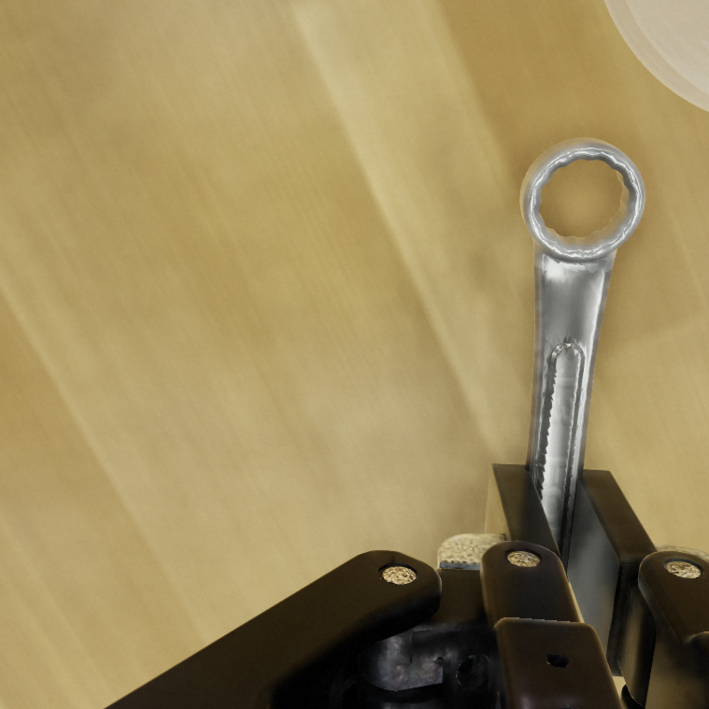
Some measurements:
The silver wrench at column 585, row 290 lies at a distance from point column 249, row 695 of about 93 millimeters.
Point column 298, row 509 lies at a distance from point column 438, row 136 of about 87 millimeters.
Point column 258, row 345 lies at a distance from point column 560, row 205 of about 70 millimeters.
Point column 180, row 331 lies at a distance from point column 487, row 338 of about 66 millimeters.
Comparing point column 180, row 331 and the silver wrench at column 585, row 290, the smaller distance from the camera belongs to the silver wrench at column 585, row 290.
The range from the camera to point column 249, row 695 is 91 millimeters.
